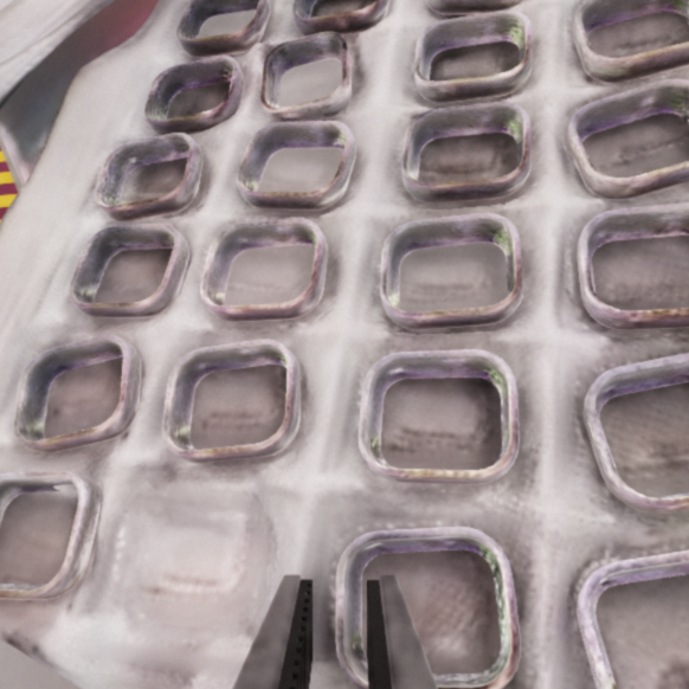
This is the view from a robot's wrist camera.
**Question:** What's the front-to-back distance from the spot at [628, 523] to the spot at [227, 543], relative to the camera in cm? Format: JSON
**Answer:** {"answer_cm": 3.5}

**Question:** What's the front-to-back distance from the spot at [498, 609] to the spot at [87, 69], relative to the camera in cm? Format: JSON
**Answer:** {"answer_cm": 17.9}

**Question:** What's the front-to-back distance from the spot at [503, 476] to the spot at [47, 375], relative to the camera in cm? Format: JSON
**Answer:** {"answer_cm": 6.3}

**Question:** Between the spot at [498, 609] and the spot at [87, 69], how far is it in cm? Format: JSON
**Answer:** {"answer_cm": 35.1}

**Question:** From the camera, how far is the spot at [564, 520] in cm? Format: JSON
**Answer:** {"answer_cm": 15.4}

